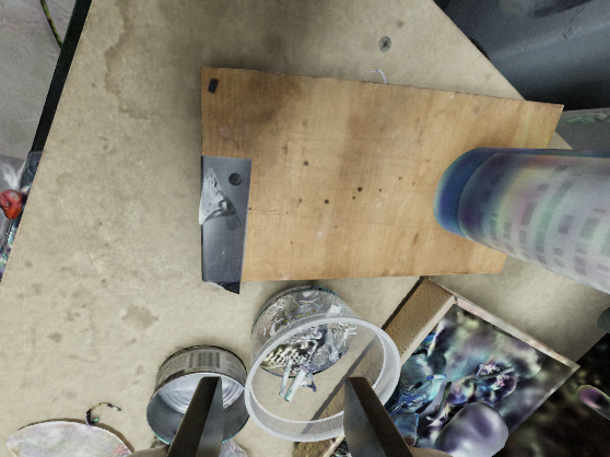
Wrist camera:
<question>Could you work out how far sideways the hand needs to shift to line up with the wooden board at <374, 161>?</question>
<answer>6.8 centimeters to the right, approximately.</answer>
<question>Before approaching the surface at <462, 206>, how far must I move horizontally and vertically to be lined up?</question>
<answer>12.6 centimeters to the right and 7.0 centimeters up to line up with the surface at <462, 206>.</answer>
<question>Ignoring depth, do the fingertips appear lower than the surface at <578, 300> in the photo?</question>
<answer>Yes.</answer>
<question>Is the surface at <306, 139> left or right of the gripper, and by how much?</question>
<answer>I'd say 1.9 centimeters to the right.</answer>
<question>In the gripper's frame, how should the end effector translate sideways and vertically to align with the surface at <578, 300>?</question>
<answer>In gripper coordinates, pointing the fingers straight at the surface at <578, 300> calls for a shift of 33.7 centimeters to the right and 2.8 centimeters down.</answer>
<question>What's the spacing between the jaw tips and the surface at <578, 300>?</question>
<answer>About 40.0 centimeters from the surface at <578, 300>.</answer>
